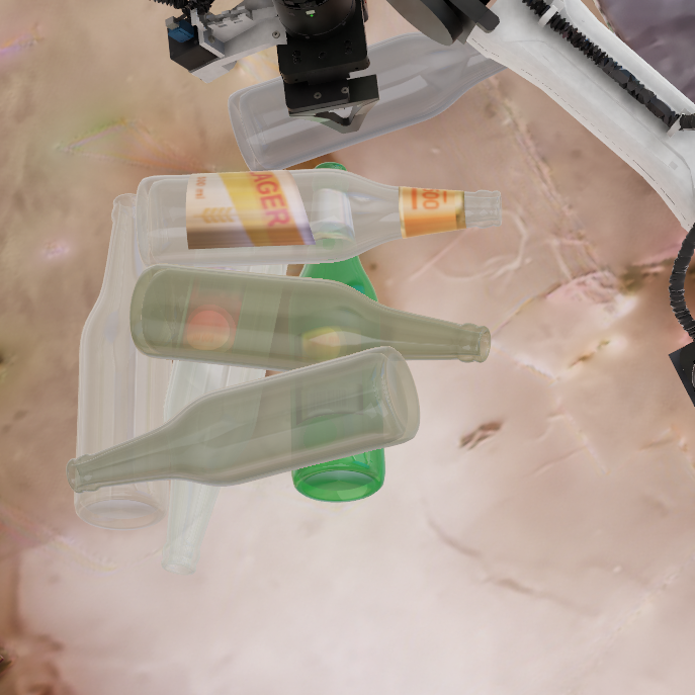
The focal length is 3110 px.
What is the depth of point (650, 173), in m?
1.915
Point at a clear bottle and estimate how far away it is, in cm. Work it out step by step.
Position in the image: (212, 212)
Edge pixels: (135, 223), (501, 208)
Size in pixels = √((501 − 135)² + (223 − 208)²) = 366 px
Actual size ≈ 27.6 cm
Distance from the camera = focal length × actual size ÷ size in pixels = 3110 × 27.6 ÷ 366 = 234.5 cm
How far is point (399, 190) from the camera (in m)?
2.341
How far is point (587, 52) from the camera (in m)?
1.888
